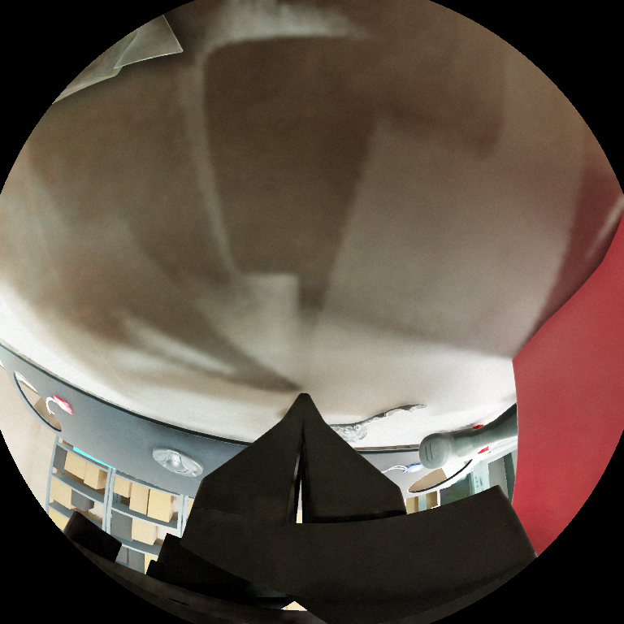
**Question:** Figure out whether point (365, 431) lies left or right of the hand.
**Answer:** right

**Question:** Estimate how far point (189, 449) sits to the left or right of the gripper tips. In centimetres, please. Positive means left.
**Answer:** 16.7

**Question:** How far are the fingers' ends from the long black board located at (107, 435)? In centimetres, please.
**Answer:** 40.6

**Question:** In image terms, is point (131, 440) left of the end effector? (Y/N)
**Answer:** Y.

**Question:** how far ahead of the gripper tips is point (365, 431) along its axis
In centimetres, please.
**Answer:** 3.7

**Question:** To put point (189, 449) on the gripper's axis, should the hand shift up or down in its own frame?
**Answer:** down

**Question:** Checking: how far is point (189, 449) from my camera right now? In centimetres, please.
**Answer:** 25.0

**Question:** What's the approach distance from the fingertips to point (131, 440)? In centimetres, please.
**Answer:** 7.5

